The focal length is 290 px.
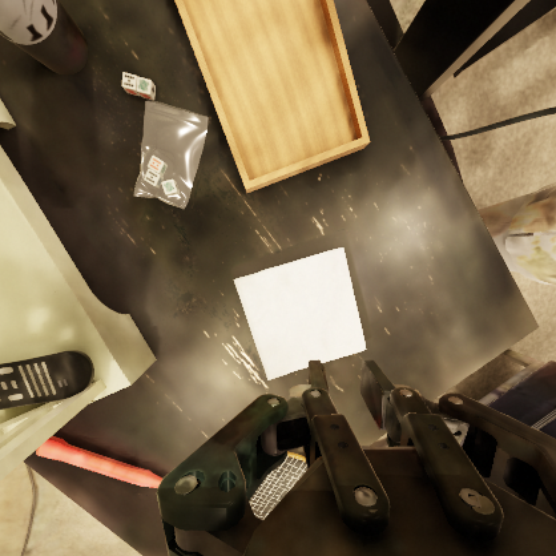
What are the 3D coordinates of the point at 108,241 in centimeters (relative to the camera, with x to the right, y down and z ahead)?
(-23.0, -3.7, 41.7)

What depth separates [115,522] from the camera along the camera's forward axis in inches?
17.45

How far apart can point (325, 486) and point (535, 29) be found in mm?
1177

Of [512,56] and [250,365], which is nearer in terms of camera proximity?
[250,365]

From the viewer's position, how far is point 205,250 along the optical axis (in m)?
0.423

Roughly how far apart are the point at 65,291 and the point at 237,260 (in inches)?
8.11

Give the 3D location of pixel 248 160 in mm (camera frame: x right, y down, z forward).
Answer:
(-38, -140, 411)

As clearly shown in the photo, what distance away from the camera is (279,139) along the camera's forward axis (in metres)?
0.411

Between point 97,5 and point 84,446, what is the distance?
590mm

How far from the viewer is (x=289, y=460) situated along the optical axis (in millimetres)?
450

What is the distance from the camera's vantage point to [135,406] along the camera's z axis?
0.432 meters

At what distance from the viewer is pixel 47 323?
1.096ft

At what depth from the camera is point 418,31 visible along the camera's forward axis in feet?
1.837

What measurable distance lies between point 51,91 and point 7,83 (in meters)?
0.049

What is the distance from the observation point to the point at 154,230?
419mm

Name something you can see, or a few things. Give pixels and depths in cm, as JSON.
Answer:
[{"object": "clear packet", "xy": [162, 174], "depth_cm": 40.0}, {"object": "white paper", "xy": [290, 301], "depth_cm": 43.1}]

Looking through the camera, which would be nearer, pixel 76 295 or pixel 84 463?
pixel 76 295

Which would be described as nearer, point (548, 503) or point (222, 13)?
point (548, 503)
